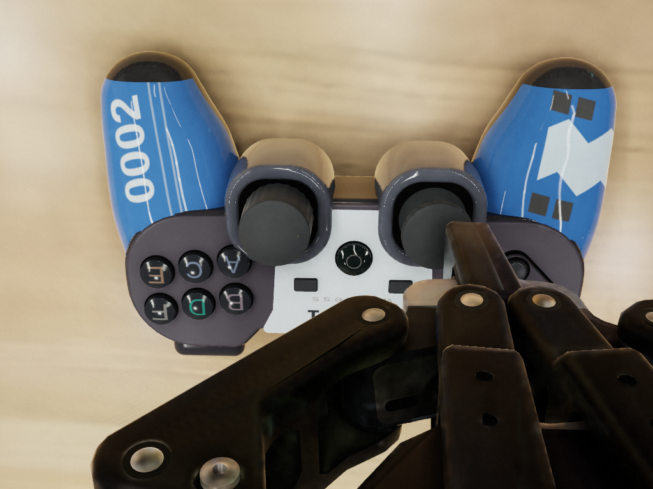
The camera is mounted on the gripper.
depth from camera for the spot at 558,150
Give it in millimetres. I'd say 191 mm.
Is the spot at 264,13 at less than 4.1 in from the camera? no
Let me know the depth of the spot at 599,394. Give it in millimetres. The depth is 91 mm.
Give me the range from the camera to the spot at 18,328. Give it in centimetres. It's about 25.8 cm away.
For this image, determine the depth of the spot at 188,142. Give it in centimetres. 19.4 cm or so.
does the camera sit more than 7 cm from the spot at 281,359 yes
